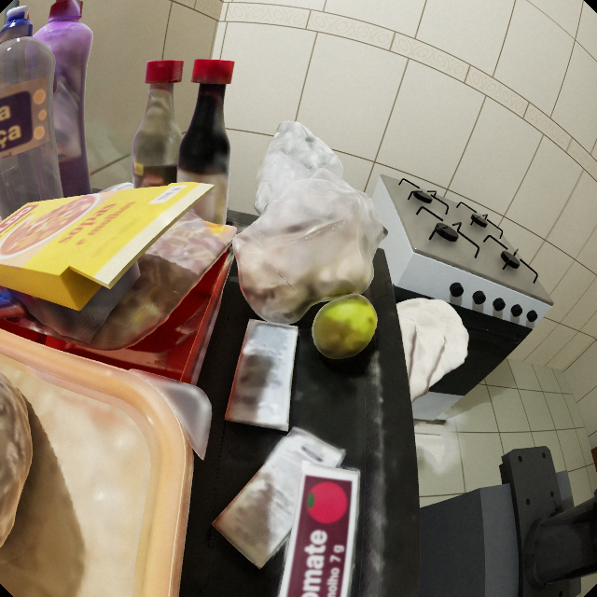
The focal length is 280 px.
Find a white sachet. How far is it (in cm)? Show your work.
Position in the image: (260, 384)
Edges: (236, 369), (291, 378)
Size in pixels = √((291 - 236)² + (378 - 369)²) = 56 px
Actual size ≈ 3.6 cm
Depth = focal length · actual size / size in pixels = 280 · 3.6 / 56 = 18.0 cm
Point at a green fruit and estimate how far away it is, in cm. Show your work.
Position in the image: (333, 321)
Edges: (314, 342), (375, 311)
Size in pixels = √((375 - 314)² + (342 - 311)²) = 68 px
Actual size ≈ 4.6 cm
Depth = focal length · actual size / size in pixels = 280 · 4.6 / 68 = 18.9 cm
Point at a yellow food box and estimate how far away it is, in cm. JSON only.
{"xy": [38, 261], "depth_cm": 6.9}
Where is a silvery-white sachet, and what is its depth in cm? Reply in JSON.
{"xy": [256, 524], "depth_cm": 11.3}
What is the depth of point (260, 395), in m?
0.163
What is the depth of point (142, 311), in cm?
11.9
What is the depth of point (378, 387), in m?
0.174
